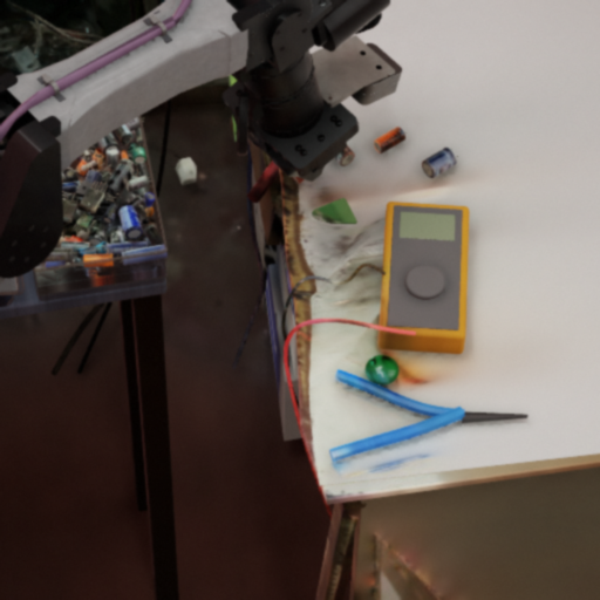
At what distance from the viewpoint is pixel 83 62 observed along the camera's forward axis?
1594mm

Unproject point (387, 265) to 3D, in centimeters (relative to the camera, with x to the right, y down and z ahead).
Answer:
(7.2, -2.8, 184.4)

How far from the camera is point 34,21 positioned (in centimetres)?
292.4

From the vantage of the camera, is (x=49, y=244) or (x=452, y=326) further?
(x=452, y=326)

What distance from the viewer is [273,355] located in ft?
8.80

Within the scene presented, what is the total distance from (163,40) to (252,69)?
0.12 metres

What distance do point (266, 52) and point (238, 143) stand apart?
0.348 feet

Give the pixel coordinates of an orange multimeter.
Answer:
(427, 241)

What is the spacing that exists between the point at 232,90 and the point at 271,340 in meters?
0.89

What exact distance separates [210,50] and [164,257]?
371 mm

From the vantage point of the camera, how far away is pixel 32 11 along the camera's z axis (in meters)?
2.85

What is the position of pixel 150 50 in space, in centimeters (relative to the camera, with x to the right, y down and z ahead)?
(-10.7, -17.9, 160.7)

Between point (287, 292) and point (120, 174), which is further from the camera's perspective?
point (287, 292)

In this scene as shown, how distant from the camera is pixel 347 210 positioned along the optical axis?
6.261 feet

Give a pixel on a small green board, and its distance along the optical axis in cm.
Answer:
(339, 208), 191.0 cm

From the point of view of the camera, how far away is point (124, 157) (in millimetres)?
2027

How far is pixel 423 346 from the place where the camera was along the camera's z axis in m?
1.82

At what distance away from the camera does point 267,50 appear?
1.67m

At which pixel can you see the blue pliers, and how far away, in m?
(437, 417), 1.778 m

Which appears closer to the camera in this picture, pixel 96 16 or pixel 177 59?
pixel 177 59
